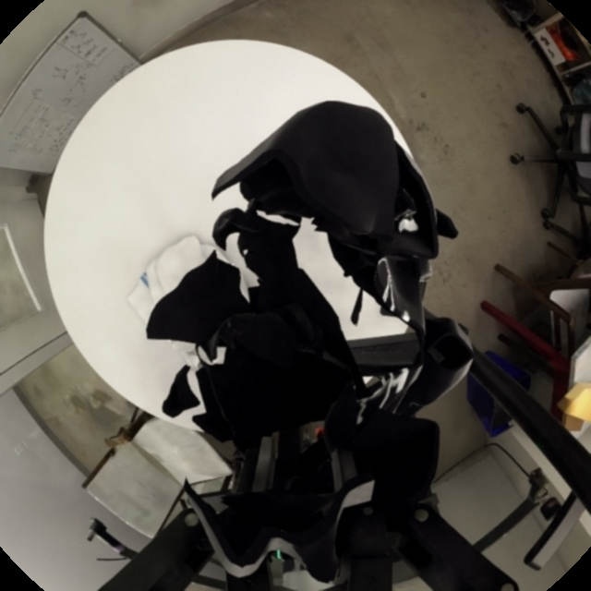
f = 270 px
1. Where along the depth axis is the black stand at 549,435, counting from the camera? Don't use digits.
eleven centimetres
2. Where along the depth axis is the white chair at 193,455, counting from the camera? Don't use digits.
one hundred centimetres
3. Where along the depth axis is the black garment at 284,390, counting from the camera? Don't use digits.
twenty-one centimetres
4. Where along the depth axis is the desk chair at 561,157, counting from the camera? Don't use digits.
sixty-eight centimetres
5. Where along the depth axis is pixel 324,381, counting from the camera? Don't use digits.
twenty-two centimetres
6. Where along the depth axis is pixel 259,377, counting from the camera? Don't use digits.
twenty-one centimetres
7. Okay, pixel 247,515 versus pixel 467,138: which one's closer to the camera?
pixel 247,515
